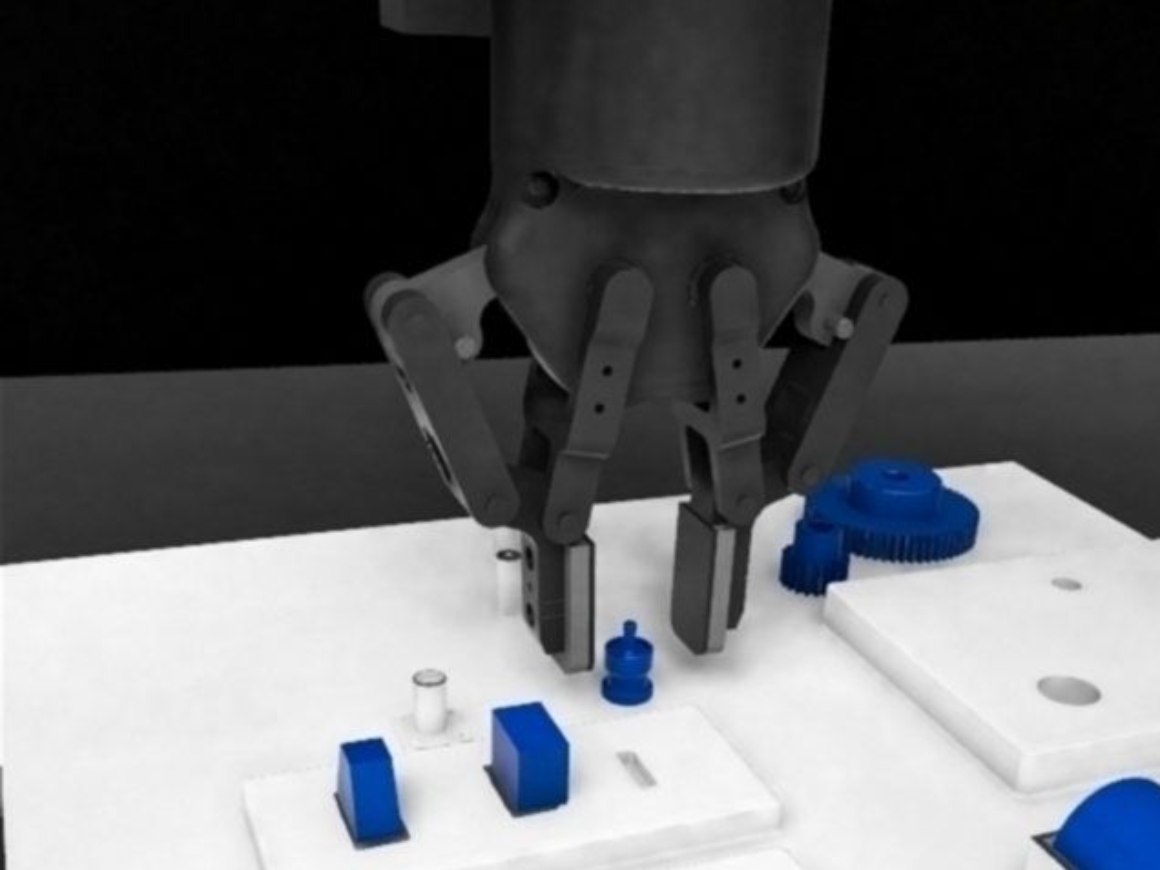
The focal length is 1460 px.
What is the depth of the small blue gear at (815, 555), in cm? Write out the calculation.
Real size ≈ 2.6 cm
Edge pixels: (810, 594), (821, 516)
Size in the image = √((821 − 810)² + (594 − 516)²) = 79 px
Distance = focal length × real size / size in the image = 1460 × 2.6 / 79 = 48.1 cm
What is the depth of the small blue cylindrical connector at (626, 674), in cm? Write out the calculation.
Real size ≈ 2.4 cm
Edge pixels: (626, 620), (626, 705)
Size in the image = 705 − 620 = 85 px
Distance = focal length × real size / size in the image = 1460 × 2.4 / 85 = 41.2 cm
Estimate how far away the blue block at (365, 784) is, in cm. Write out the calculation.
Real size ≈ 2.2 cm
Edge pixels: (359, 740), (373, 838)
Size in the image = √((373 − 359)² + (838 − 740)²) = 99 px
Distance = focal length × real size / size in the image = 1460 × 2.2 / 99 = 32.4 cm
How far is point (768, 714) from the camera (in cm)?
39.8
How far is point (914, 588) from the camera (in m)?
0.446
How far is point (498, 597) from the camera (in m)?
0.440
